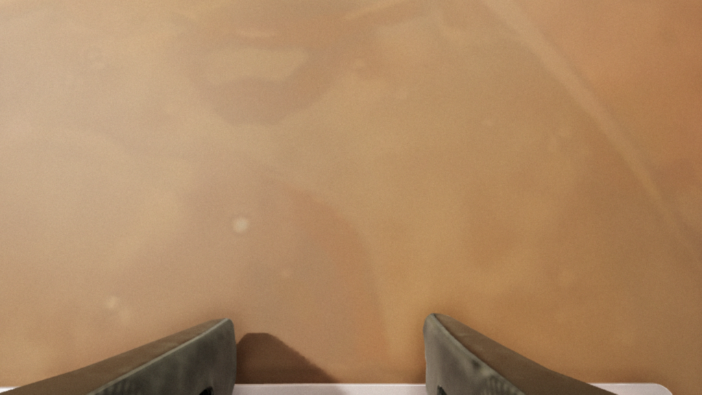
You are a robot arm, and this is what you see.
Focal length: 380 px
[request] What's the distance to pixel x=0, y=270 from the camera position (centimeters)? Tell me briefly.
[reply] That's 9.0 cm.
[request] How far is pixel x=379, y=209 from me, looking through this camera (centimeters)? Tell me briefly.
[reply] Roughly 9.3 cm from the viewpoint.
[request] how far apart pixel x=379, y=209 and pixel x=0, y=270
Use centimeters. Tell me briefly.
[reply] My estimate is 9.1 cm.
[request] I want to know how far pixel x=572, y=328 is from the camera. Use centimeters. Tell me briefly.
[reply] Depth: 8.6 cm.
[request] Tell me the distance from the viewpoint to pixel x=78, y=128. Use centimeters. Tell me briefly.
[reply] Close to 9.8 cm.
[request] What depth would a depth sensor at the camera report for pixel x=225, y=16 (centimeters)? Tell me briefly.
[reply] About 10.6 cm from the camera.
